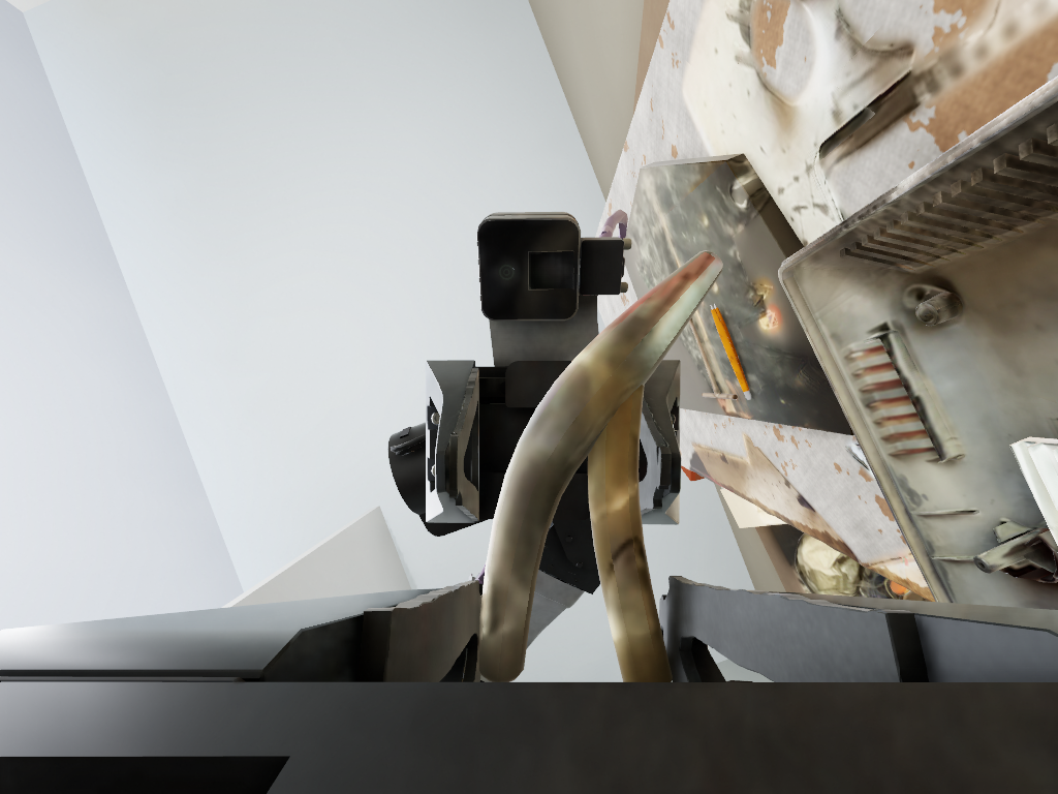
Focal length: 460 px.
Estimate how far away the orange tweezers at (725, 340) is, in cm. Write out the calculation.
Actual size ≈ 10.1 cm
Opposite edges: (713, 306), (748, 400)
Size in pixels = √((748 − 713)² + (400 − 306)²) = 100 px
Distance = focal length × actual size / size in pixels = 460 × 10.1 / 100 = 46.5 cm
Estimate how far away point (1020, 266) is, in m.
0.187
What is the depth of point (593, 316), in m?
0.219
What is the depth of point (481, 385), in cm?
20.9
